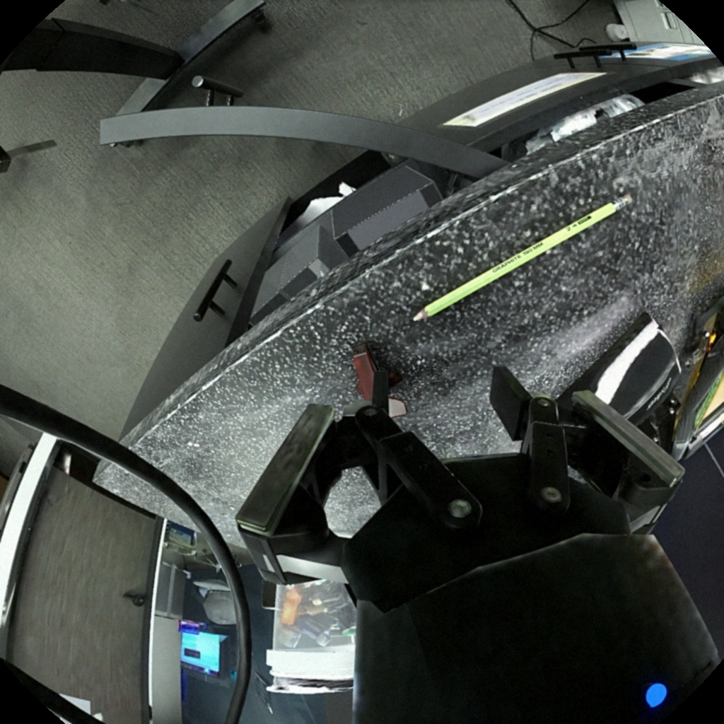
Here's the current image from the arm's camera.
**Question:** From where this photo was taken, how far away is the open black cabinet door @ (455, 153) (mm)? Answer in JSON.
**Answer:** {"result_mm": 173}

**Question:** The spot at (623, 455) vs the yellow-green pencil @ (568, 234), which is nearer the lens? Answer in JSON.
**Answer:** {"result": "spot at (623, 455)"}

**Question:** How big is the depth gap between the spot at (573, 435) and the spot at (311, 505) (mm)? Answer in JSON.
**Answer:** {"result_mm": 33}

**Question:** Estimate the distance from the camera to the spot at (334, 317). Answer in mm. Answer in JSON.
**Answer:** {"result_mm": 206}

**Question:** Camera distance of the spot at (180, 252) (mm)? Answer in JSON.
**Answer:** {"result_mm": 967}

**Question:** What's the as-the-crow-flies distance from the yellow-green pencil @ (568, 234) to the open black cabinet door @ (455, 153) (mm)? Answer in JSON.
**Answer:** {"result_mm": 90}

